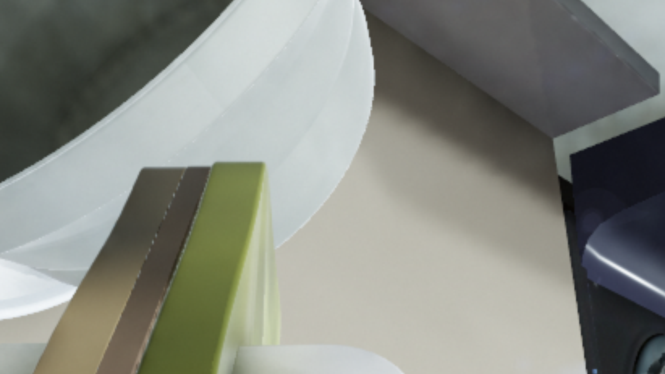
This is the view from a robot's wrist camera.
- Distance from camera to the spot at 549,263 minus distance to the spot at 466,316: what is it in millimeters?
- 109 mm
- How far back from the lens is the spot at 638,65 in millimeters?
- 678 mm
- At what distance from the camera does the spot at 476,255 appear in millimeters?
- 604 mm
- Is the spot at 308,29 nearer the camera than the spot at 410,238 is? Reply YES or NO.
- YES
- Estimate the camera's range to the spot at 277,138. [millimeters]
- 250 mm
